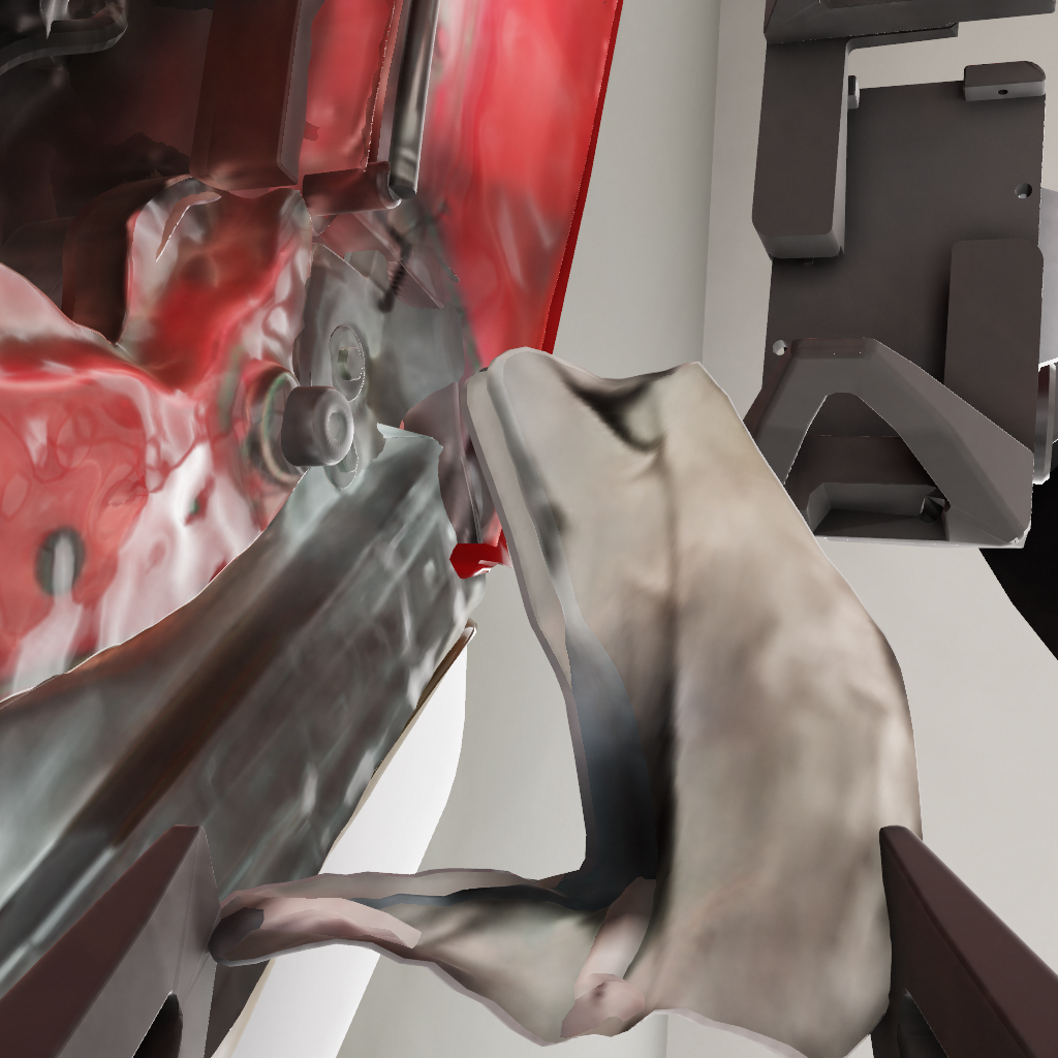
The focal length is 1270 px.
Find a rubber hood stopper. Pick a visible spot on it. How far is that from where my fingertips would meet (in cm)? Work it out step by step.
Where the fingertips would meet: pixel (538, 869), depth ≈ 12.3 cm
Rubber hood stopper: pixel (312, 426), depth ≈ 32.1 cm
Ahead = object depth - fingertip depth = 32.1 - 12.3 = 19.8 cm
Right of the fingertips ≈ -5.6 cm
Down from the fingertips ≈ -5.9 cm
Straight-line distance = √(ahead² + right² + down²) = √(19.8² + (-5.6)² + (-5.9)²) = 21.4 cm
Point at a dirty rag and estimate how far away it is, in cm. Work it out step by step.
Location: (709, 713)
Edges: (531, 1041), (703, 366)
Size in the image = √((703 - 531)² + (1041 - 366)²) = 697 px
Actual size ≈ 7.2 cm
Depth = focal length · actual size / size in the image = 1270 · 7.2 / 697 = 13.1 cm
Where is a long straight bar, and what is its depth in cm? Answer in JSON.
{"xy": [413, 41], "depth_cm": 35.7}
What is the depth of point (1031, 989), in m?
0.092
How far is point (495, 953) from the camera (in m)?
0.129
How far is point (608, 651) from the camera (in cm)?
13.7
